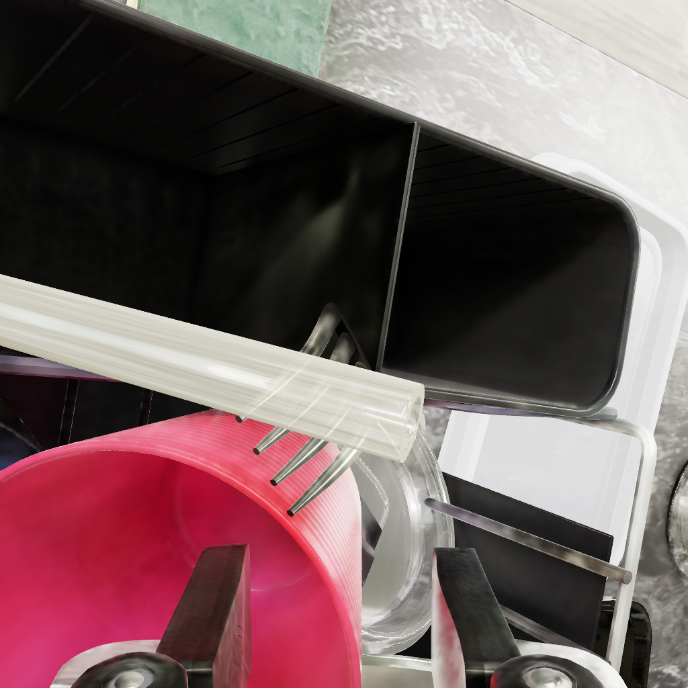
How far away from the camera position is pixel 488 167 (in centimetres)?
18.9

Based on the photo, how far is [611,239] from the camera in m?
0.215

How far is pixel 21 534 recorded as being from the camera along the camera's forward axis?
150 millimetres

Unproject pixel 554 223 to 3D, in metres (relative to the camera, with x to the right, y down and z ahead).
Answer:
(0.063, -0.036, 0.228)

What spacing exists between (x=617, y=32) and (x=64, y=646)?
1863 millimetres

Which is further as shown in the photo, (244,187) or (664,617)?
(664,617)

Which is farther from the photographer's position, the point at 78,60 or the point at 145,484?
the point at 145,484

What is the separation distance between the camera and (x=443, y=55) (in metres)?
0.370

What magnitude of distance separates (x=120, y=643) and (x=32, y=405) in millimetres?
191

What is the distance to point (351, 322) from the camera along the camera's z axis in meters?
0.170

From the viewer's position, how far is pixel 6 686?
0.479ft

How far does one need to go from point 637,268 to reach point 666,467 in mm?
335

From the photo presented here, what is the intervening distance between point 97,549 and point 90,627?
17 mm

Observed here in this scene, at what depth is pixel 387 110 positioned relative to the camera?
162 millimetres

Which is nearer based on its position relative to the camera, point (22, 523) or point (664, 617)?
point (22, 523)

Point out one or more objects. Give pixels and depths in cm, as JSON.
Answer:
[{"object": "drinking straw", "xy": [178, 361], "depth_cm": 9.7}, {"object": "fork", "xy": [336, 320], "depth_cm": 13.8}]

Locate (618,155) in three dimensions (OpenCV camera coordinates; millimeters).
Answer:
(160, -110, 447)

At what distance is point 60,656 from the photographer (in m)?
0.160
